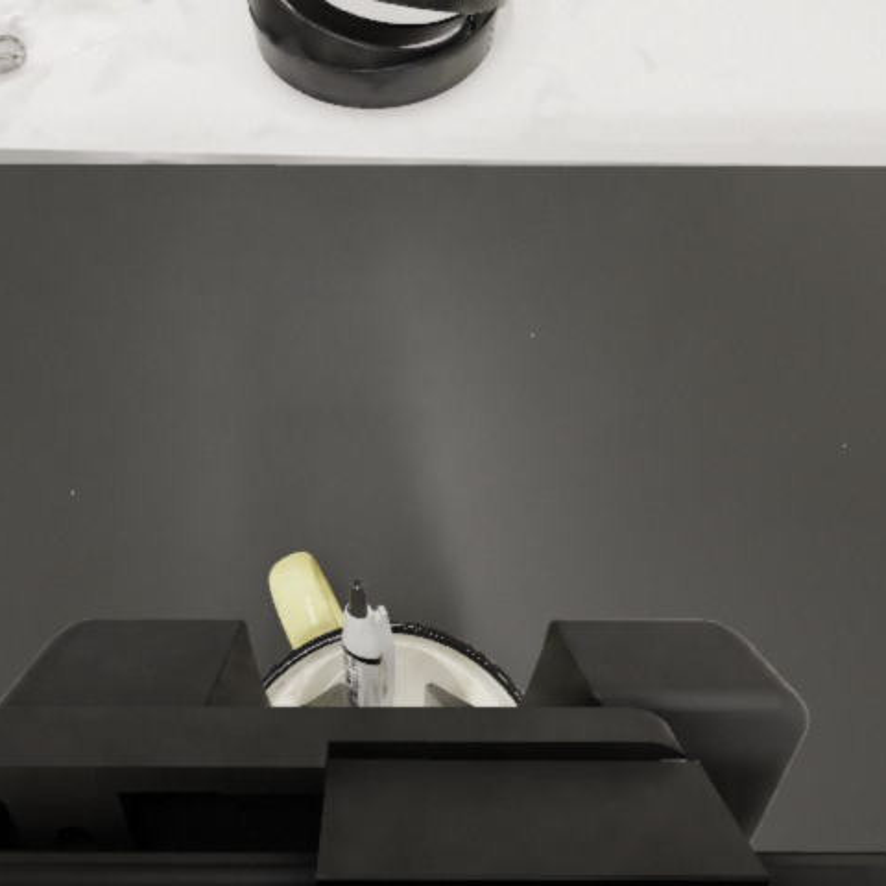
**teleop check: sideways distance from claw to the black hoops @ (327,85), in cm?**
left 4.0

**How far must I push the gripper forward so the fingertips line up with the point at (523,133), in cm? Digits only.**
30.7

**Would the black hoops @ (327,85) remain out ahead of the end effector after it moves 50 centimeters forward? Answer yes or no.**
No

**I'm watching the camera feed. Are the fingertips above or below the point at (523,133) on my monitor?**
Below

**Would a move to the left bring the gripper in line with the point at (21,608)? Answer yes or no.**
Yes

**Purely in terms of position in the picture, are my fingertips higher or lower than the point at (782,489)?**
Lower

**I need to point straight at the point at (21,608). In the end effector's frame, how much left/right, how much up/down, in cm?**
left 17.0; down 2.7

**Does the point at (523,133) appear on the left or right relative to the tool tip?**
right

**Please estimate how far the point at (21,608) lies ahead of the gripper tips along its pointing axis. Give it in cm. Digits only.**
6.9

